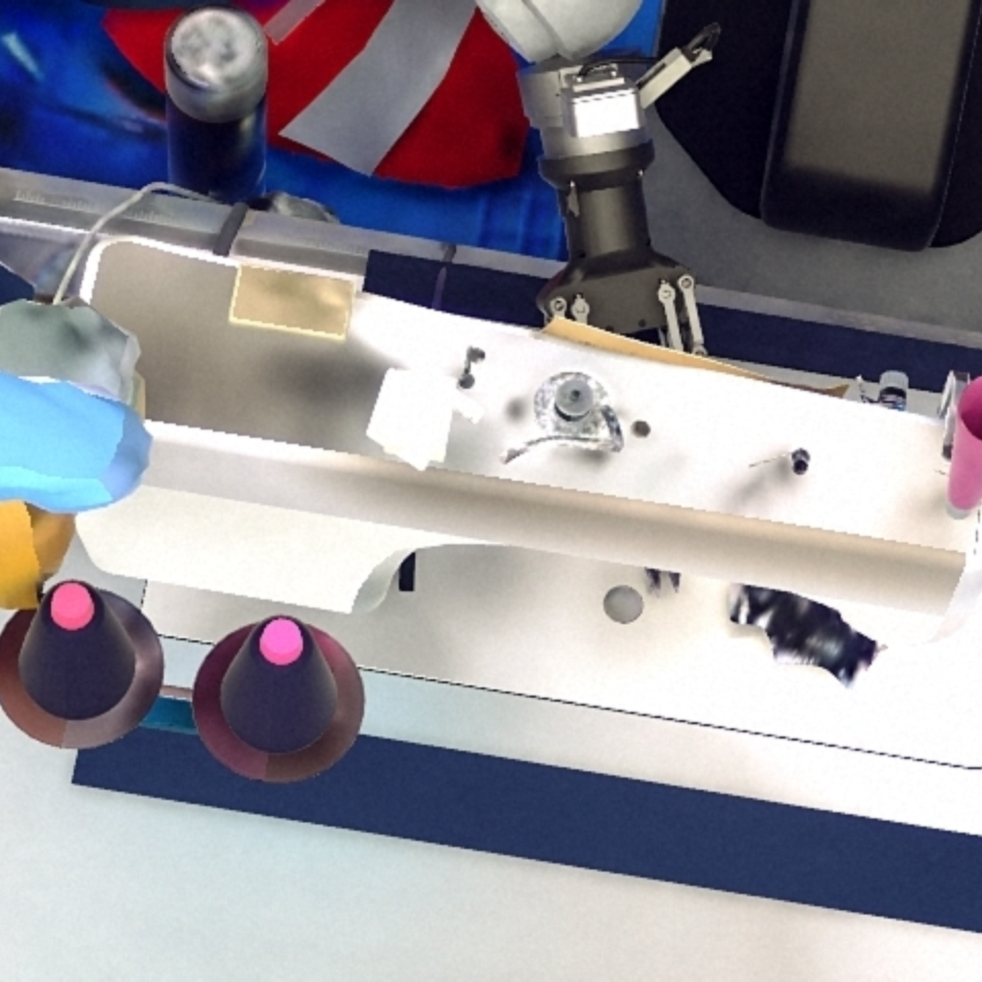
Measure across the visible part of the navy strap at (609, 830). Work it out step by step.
True size ≈ 5.8 cm
Endpoints: (603, 871), (619, 775)
Size in pixels = √((619 − 603)² + (871 − 775)²) = 97 px
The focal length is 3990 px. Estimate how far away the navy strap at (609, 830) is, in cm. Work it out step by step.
Depth = focal length × true size ÷ size in pixels = 3990 × 5.8 ÷ 97 = 238.6 cm
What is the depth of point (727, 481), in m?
2.158
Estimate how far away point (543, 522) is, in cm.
218.1
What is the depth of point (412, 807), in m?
2.305
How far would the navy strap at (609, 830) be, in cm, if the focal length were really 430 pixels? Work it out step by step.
Depth = focal length × true size ÷ size in pixels = 430 × 5.8 ÷ 97 = 25.7 cm
